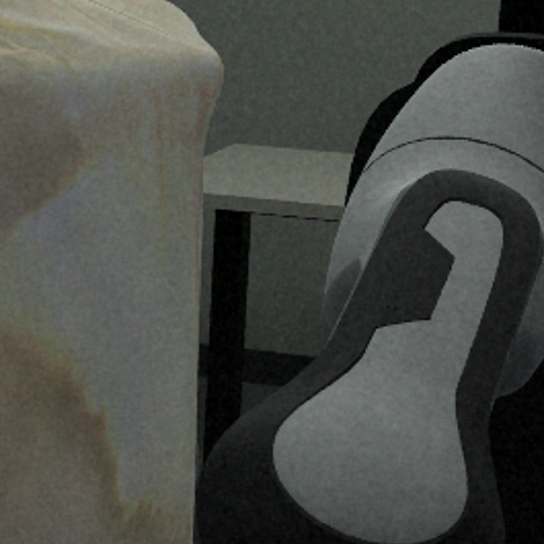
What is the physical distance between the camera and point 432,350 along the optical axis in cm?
66.6

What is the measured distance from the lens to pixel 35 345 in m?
0.231

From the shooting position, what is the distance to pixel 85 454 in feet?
0.790

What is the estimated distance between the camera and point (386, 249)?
714 millimetres

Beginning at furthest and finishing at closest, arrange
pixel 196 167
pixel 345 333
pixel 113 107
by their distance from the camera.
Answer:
pixel 345 333 > pixel 196 167 > pixel 113 107

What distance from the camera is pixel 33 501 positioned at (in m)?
0.236

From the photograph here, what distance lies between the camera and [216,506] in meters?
0.603

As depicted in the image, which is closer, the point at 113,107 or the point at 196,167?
the point at 113,107

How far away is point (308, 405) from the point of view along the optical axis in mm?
624

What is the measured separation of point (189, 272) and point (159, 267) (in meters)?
0.016

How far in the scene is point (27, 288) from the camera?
22.9 cm

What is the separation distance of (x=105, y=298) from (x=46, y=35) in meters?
0.034

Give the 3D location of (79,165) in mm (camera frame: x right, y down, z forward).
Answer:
(-23, -13, 234)

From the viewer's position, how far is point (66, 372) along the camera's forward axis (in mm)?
235

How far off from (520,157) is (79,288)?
61.8 cm

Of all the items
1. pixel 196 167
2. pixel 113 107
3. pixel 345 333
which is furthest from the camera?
pixel 345 333

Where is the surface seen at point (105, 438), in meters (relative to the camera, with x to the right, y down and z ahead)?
(-0.021, 0.021, 0.243)

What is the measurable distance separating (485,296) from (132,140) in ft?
1.543

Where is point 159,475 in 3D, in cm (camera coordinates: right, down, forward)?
(-1.5, 2.7, 25.9)

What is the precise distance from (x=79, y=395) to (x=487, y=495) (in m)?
0.399

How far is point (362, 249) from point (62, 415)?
0.533 metres
